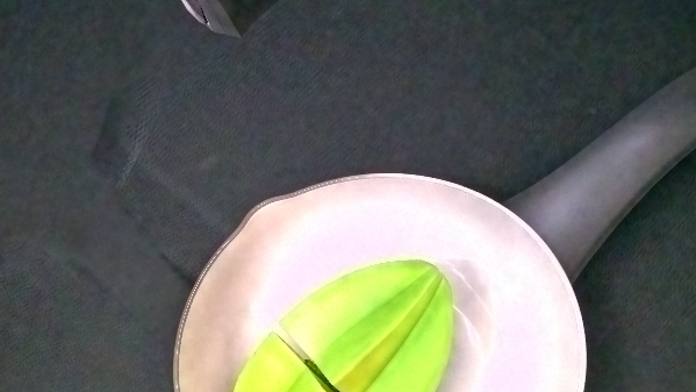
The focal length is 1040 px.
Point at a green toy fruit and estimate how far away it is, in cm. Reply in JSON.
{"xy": [395, 366], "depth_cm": 30.5}
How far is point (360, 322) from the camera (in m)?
0.31
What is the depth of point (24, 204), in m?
0.40
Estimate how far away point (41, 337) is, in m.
0.37
